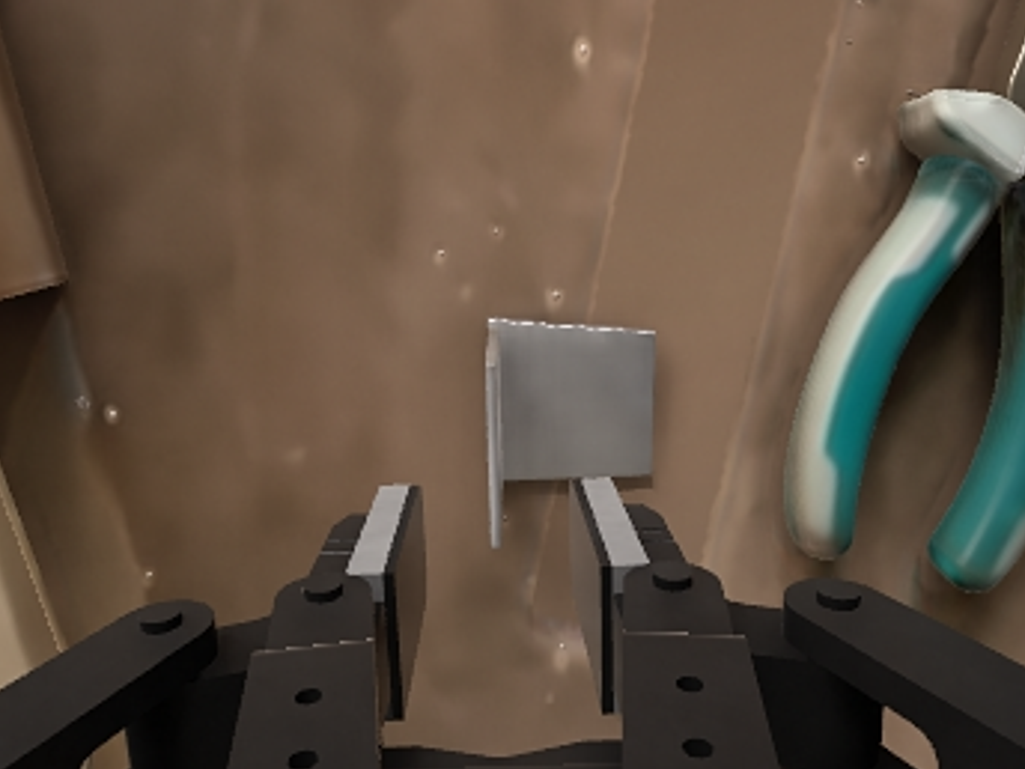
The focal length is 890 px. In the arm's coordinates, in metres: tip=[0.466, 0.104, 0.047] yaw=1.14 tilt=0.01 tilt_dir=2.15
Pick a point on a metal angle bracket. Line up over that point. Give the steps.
Metal angle bracket: at (597, 418)
Spot straight below the gripper: (495, 484)
Gap right in the image ≈ 0.025 m
Gap up in the image ≈ 0.003 m
Image right, in the arm's axes = (cos(yaw), sin(yaw)) = (cos(1.14), sin(1.14)) = (0.418, 0.909)
Image up, in the arm's axes = (-sin(yaw), cos(yaw)) = (-0.909, 0.418)
Move = gap right * image right + gap up * image up = 0.025 * (0.418, 0.909) + 0.003 * (-0.909, 0.418) = (0.008, 0.024) m
Goal = tip + move = (0.466, 0.104) + (0.008, 0.024) = (0.474, 0.128) m
Length of the move = sqrt(0.008^2 + 0.024^2) = 0.025 m
Lined up to begin with (within 0.02 m)? 0.025 >= 0.02, so no
